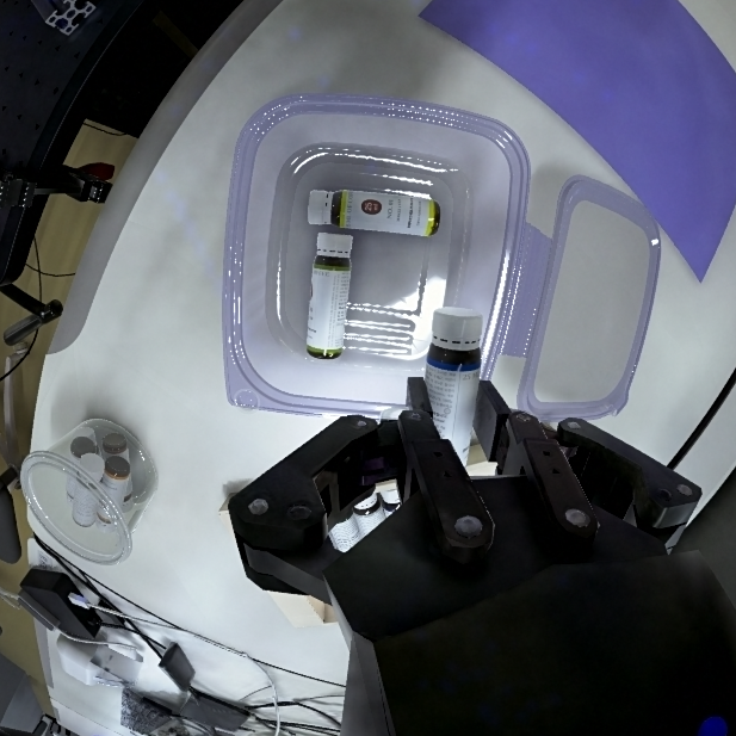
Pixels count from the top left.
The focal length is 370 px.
extra camera distance the clear plastic container at (123,481) compared to the small bottle at (371,215) = 3.3 cm
extra camera distance the spot at pixel (335,718) compared to the spot at pixel (57,366) = 26.4 cm
extra camera distance the spot at pixel (220,583) compared to the spot at pixel (296,431) = 6.5 cm
extra camera distance the spot at pixel (192,731) compared to the spot at pixel (303,74) = 40.9 cm
depth of the spot at pixel (686,189) = 21.8 cm
3D dist the spot at pixel (303,74) to the small bottle at (371,215) = 11.7 cm
direct distance the spot at pixel (296,431)–the clear plastic container at (123,481) = 14.7 cm
